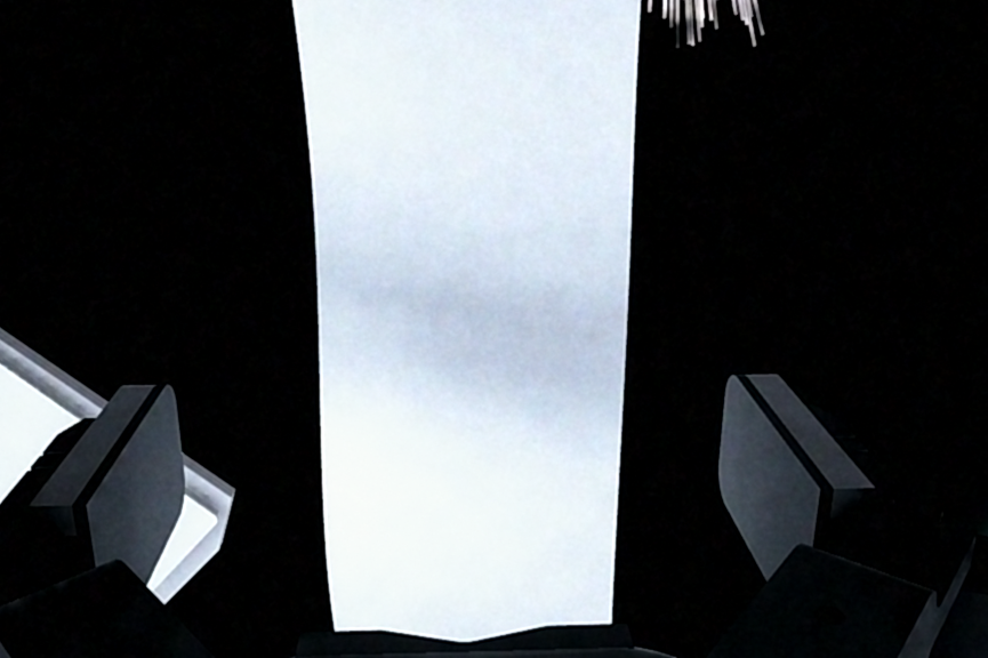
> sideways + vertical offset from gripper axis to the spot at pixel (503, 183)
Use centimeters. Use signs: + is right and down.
+1.1, -2.8
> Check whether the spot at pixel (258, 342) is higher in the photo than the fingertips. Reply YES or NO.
YES
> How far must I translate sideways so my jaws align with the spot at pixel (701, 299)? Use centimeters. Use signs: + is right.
+5.5
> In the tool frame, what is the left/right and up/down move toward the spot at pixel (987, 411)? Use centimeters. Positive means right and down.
+12.2, +2.6
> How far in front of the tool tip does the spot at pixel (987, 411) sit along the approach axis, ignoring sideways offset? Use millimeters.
51
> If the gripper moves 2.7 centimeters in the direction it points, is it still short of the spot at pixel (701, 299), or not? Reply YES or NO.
YES
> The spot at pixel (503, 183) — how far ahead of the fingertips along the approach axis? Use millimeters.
51
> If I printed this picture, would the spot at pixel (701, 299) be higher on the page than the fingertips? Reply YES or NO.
YES
